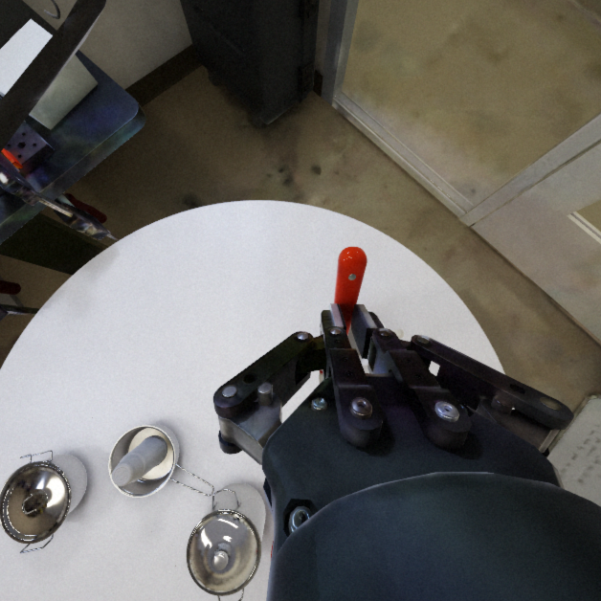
The range from the camera to the silver container near column 78, row 484 is 14 inches.
The silver pan near column 154, row 478 lies at a distance from the tall silver pot near column 241, row 501 of about 6 inches.
Seen from the camera, the tall silver pot near column 241, row 501 lies at a depth of 13 inches.
The range from the camera to the silver lid near column 228, row 554 is 12 inches.
In terms of distance to the camera, between the point at column 147, row 516 and the point at column 103, row 166 the larger belongs to the point at column 103, row 166.
Taking depth into account, the silver lid near column 228, row 554 and the point at column 103, row 166 are 69 inches apart.
Measured from the camera, the silver pan near column 154, row 478 is 15 inches away.
